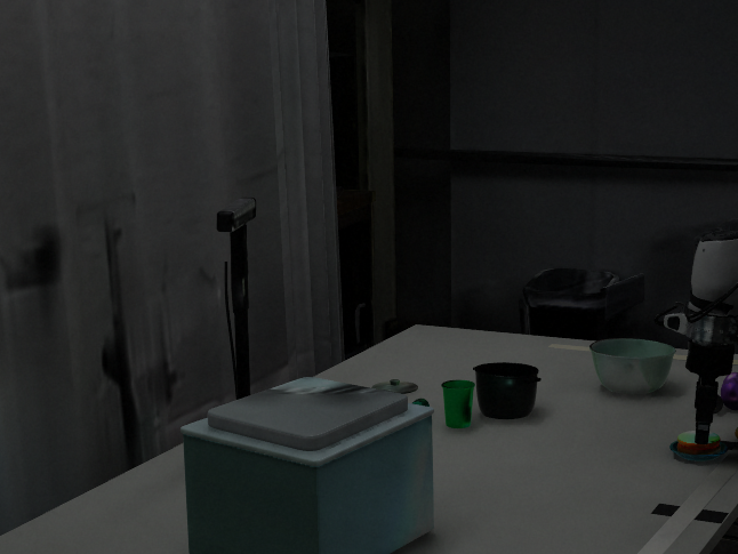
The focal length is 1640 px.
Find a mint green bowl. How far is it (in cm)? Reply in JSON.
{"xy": [638, 363], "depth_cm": 310.2}
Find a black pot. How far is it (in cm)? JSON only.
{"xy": [496, 395], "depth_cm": 299.3}
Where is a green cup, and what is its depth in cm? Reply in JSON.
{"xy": [459, 398], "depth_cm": 294.0}
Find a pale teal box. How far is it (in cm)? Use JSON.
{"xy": [320, 451], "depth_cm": 221.3}
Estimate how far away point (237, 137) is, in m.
3.318
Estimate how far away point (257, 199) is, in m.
3.385
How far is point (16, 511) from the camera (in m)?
2.672
